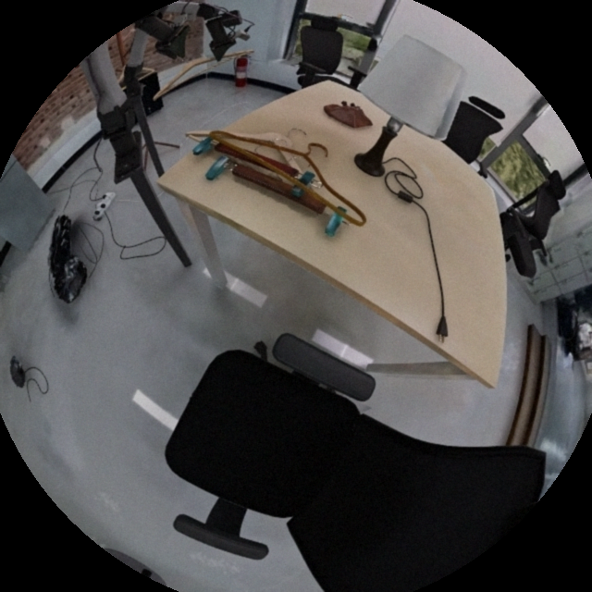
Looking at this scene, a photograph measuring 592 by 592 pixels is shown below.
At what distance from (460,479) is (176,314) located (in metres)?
1.21

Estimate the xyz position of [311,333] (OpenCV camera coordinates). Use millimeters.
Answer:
(77, 189, 1096)

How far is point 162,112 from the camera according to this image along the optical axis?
1.43 m

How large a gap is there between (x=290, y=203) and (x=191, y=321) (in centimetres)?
84.1

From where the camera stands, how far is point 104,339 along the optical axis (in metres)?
0.86

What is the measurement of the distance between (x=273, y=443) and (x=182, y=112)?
2688 mm

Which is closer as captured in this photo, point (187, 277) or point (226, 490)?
point (226, 490)

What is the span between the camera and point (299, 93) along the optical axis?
577 mm

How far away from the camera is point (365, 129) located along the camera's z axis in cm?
55.9

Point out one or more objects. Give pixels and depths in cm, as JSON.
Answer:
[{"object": "pale wooden hanger", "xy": [166, 87], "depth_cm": 44.3}, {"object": "black office chair", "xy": [384, 517], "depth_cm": 25.0}, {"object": "brown leather pouch", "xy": [351, 117], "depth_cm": 52.2}, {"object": "brown trouser hanger", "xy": [243, 173], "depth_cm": 38.3}, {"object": "table lamp", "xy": [413, 86], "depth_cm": 21.0}]

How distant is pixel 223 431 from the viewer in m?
0.50

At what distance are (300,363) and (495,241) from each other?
802 mm

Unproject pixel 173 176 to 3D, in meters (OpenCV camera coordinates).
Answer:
(-0.269, -0.263, 0.379)

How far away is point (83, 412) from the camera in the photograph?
0.70 meters

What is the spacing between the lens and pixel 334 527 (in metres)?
0.31

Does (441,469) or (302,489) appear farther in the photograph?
(302,489)

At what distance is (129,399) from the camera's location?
81.6cm

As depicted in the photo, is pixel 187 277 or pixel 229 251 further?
pixel 229 251
